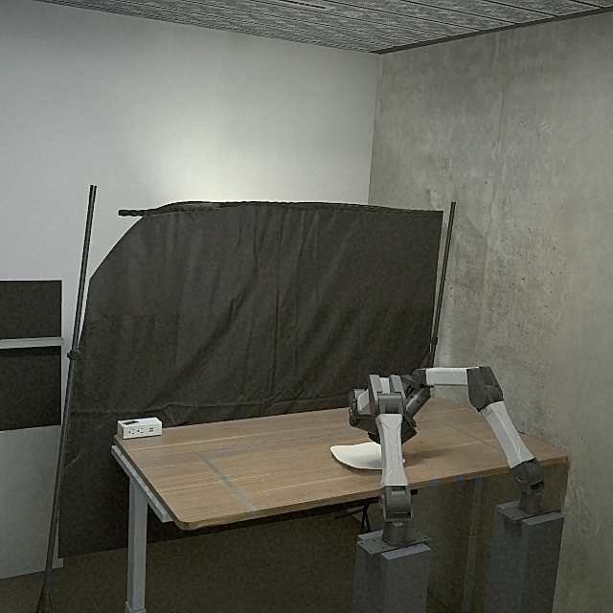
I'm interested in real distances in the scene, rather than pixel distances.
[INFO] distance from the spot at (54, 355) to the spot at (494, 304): 6.2 ft
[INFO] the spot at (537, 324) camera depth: 9.5 ft
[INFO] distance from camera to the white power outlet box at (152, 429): 8.8 ft
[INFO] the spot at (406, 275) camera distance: 10.6 ft
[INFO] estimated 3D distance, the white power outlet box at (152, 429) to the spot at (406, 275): 4.1 ft
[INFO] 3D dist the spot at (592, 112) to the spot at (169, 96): 5.8 ft
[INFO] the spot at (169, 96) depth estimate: 11.0 ft
